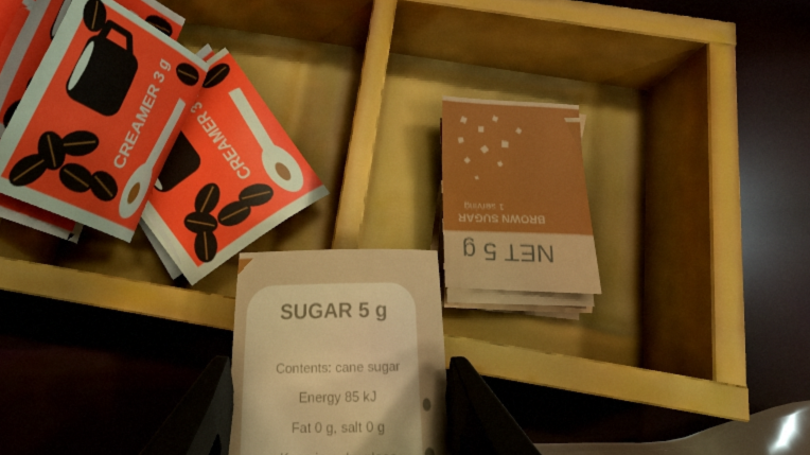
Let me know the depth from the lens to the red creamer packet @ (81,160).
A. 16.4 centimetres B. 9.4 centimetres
A.
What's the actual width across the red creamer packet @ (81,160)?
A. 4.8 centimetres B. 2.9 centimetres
A.
